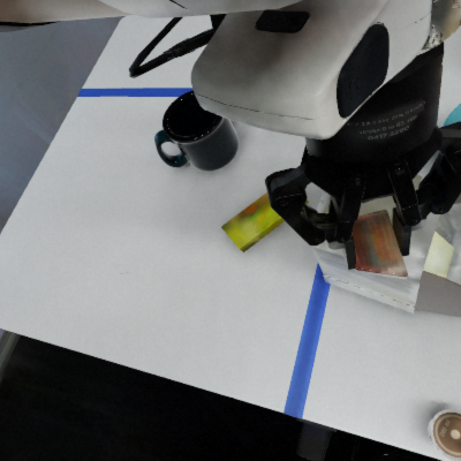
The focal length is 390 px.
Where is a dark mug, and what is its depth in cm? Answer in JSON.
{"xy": [214, 143], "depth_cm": 61.7}
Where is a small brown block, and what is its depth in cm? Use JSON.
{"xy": [375, 259], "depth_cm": 31.2}
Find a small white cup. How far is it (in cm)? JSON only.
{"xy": [443, 428], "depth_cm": 39.0}
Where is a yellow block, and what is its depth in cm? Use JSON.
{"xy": [257, 213], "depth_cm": 59.6}
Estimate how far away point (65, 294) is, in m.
0.644
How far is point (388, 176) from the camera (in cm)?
24.9
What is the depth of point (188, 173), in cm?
68.7
